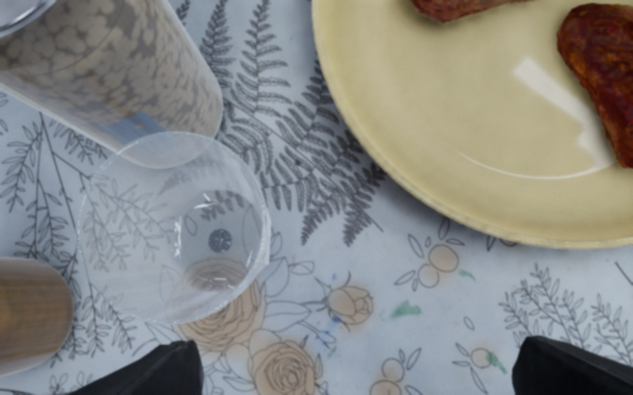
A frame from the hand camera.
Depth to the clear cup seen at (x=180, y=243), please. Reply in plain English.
Looks like 23.0 centimeters.
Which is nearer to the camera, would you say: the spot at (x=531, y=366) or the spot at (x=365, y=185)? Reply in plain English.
The spot at (x=531, y=366).
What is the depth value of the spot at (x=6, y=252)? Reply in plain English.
It's roughly 24.1 centimeters from the lens.
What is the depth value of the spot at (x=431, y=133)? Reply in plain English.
Maybe 23.3 centimeters.
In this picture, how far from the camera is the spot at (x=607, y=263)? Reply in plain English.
That's 22.8 centimeters.
